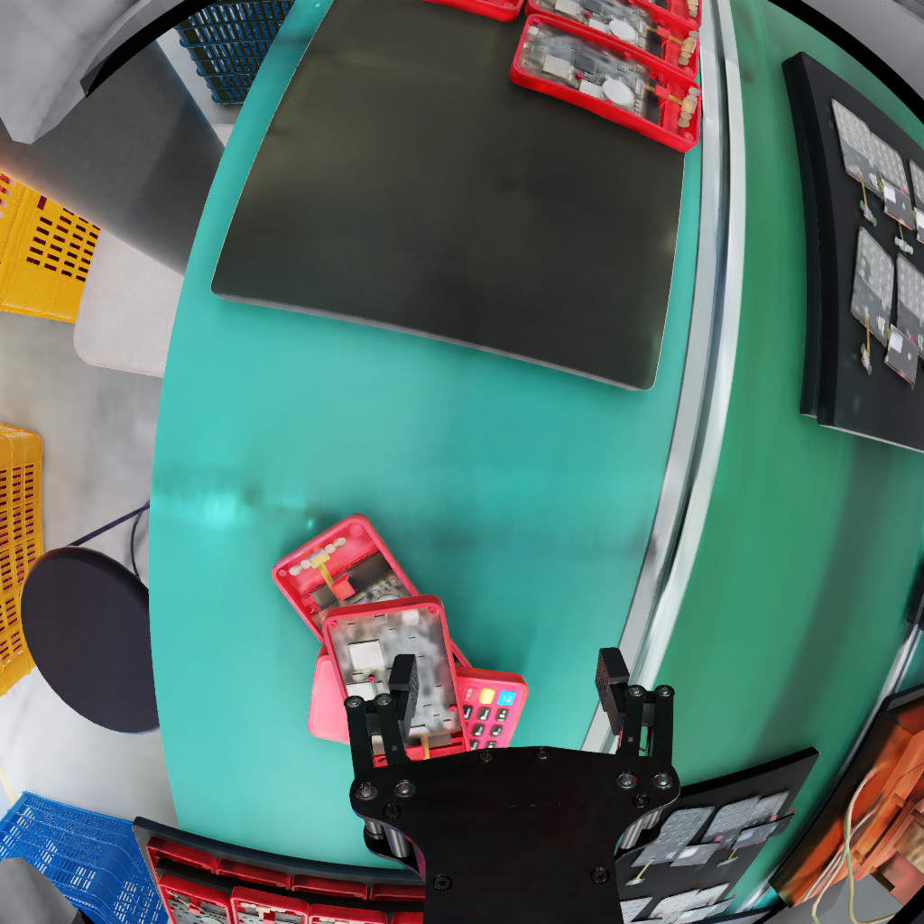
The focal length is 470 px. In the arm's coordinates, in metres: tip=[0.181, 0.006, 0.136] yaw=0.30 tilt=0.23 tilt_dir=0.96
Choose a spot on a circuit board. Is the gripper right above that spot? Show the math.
Circuit board: at (679, 833)
Spot straight below the gripper: (469, 582)
Offset right in the image ≈ 0.195 m
Offset up in the image ≈ -0.293 m
Image right, in the arm's axes = (cos(yaw), sin(yaw)) = (cos(0.30), sin(0.30)) = (0.955, 0.296)
Image up, in the arm's axes = (-sin(yaw), cos(yaw)) = (-0.296, 0.955)
Move = offset right × image right + offset up × image up = 0.195 × (0.955, 0.296) + (-0.293) × (-0.296, 0.955) = (0.273, -0.222) m
Goal = tip + move = (0.181, 0.006) + (0.273, -0.222) = (0.454, -0.216) m
Distance to move = √(0.273² + (-0.222)²) = 0.352 m
Lined up (within 0.02 m)? 0.352 ≥ 0.02, so no
